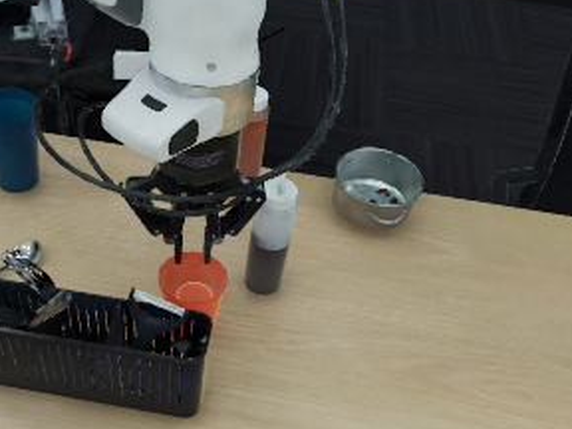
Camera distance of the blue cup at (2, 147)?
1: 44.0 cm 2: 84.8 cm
2: 84.8 cm

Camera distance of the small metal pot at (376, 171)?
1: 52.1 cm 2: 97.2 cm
2: 97.2 cm

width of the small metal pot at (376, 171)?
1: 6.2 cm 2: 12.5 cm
2: 12.5 cm

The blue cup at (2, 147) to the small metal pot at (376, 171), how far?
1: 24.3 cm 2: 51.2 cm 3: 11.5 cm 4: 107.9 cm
2: 51.2 cm

